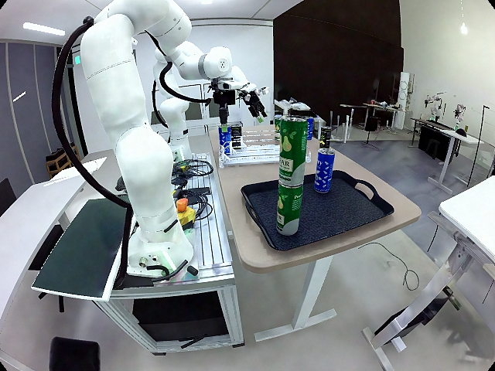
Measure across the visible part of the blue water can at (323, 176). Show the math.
Physical size ≈ 13.9 cm
Edges: (321, 193), (327, 148)
Apparent size = √((327 - 321)² + (193 - 148)²) = 45 px
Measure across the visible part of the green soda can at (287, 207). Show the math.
Physical size ≈ 5.0 cm
Edges: (277, 207), (300, 208)
Apparent size = √((300 - 277)² + (208 - 207)²) = 23 px
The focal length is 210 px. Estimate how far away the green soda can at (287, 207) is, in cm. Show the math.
Distance = focal length · physical size / apparent size = 210 · 5.0 / 23 = 45.7 cm
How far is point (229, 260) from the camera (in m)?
0.590
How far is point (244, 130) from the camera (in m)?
1.368
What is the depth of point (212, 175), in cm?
110.2
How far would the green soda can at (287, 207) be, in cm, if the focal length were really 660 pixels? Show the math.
Distance = focal length · physical size / apparent size = 660 · 5.0 / 23 = 143.5 cm
